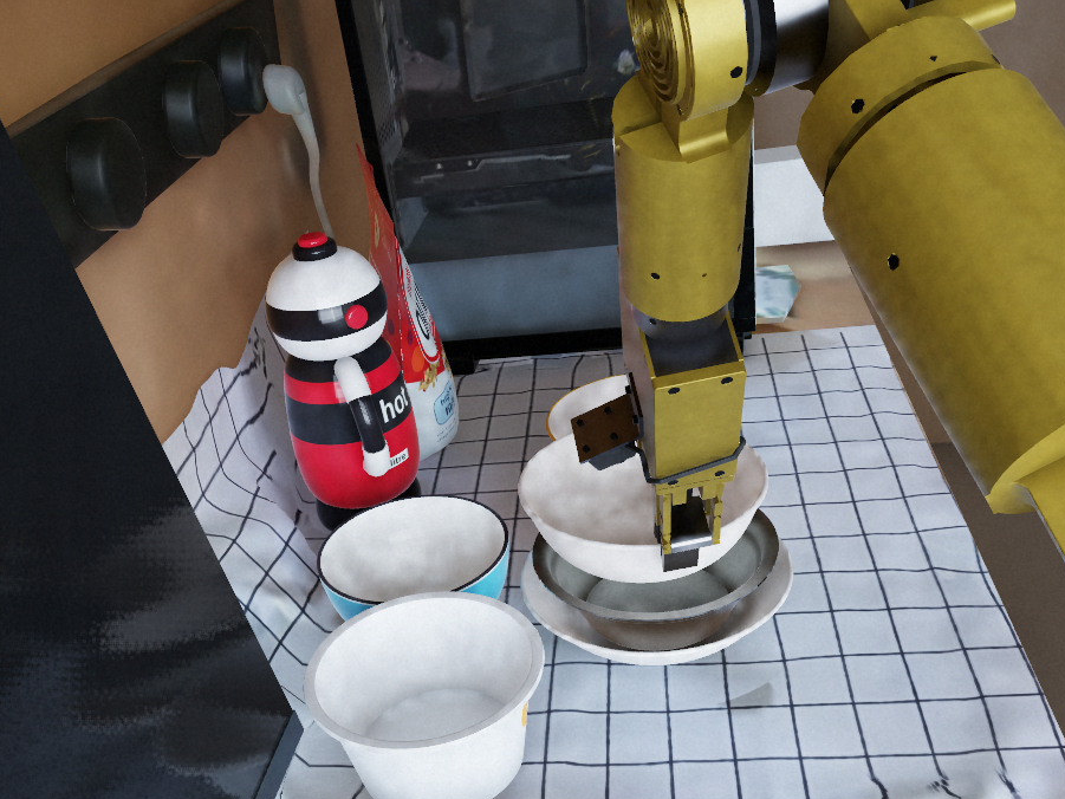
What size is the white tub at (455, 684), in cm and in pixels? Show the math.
Actual size ≈ 13.7 cm
Edges: (351, 761), (532, 624)
Apparent size = √((532 - 351)² + (761 - 624)²) = 227 px
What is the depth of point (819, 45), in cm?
36.4
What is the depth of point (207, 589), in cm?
56.6
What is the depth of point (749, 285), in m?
1.110
